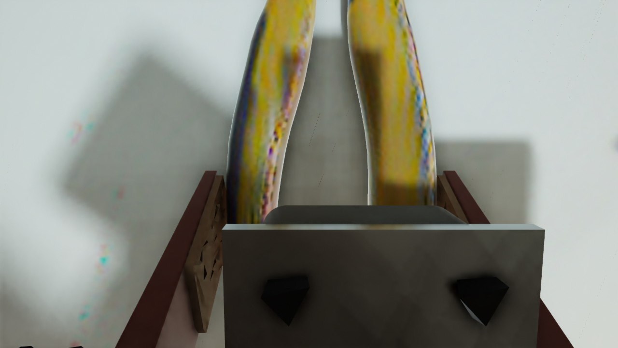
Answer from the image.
Is the distance from the camera to the surface at <406, 143> smaller than the distance from the camera to the surface at <512, 83>?
Yes.
Is the distance from the camera to the surface at <283, 214> smaller than the distance from the camera to the surface at <54, 299>?
Yes.
How far do you reckon the surface at <144, 244> is from the surface at <283, 214>? [inches]
5.0 in.
i need the depth for the surface at <128, 161>
[inches]
6.1 in.
